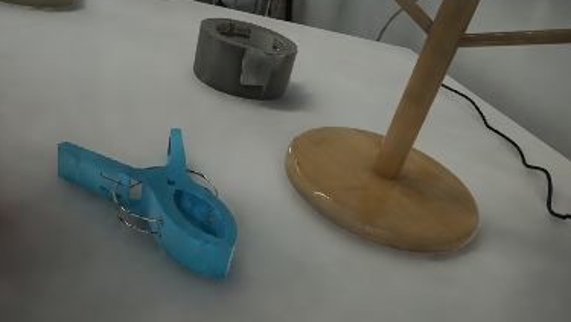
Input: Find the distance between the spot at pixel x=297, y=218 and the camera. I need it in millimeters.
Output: That's 300 millimetres.
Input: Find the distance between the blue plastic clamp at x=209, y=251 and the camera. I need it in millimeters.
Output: That's 227 millimetres.
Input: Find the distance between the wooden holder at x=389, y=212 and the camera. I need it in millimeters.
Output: That's 308 millimetres.
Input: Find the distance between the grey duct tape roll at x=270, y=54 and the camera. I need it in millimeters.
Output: That's 434 millimetres.
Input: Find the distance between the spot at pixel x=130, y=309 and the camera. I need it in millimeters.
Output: That's 207 millimetres.
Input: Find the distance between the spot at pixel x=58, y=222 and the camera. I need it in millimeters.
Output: That's 243 millimetres.
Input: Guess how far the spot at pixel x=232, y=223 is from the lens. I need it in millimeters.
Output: The depth is 242 millimetres.
